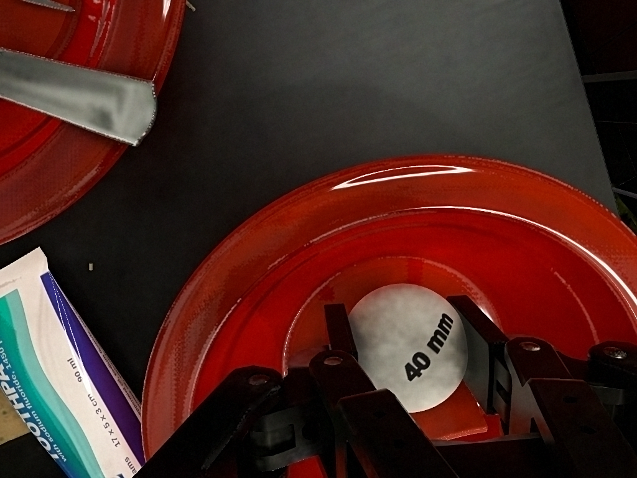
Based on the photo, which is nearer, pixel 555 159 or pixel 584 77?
pixel 555 159

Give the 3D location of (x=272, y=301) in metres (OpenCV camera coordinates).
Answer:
(-0.016, 0.021, 0.168)

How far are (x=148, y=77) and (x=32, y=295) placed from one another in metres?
0.095

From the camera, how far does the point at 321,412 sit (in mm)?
118

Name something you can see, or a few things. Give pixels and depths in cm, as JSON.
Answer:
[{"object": "fork", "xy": [74, 102], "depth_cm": 12.3}]

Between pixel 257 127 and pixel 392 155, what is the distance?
0.050m

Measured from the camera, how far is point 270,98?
17.7 cm

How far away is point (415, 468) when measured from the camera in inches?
3.13

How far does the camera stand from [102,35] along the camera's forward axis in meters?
0.132

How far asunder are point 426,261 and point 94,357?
128 mm

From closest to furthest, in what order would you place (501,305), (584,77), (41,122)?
(41,122) → (501,305) → (584,77)

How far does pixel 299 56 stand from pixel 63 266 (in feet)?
0.385

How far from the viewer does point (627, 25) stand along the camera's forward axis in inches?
34.51

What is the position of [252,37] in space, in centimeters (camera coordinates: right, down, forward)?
(-2.3, -6.9, 17.1)

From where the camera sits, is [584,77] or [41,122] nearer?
[41,122]

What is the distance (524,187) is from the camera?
5.47 inches

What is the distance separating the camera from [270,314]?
177 mm

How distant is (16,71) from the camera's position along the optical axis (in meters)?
0.123
